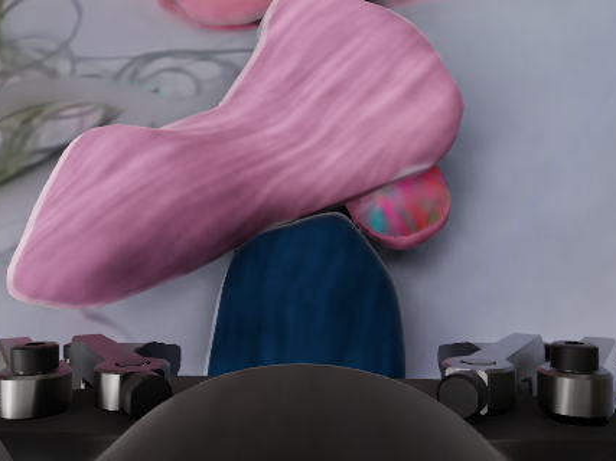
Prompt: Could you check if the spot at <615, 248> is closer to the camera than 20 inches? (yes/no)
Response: Yes.

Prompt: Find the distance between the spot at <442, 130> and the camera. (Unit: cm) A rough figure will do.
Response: ~22 centimeters.

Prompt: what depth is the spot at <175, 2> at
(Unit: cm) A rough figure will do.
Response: ~29 centimeters.

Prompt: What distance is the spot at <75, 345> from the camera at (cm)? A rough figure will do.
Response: ~11 centimeters.

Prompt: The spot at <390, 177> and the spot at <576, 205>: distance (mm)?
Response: ~83 millimeters.

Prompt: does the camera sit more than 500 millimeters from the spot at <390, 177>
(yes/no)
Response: No.

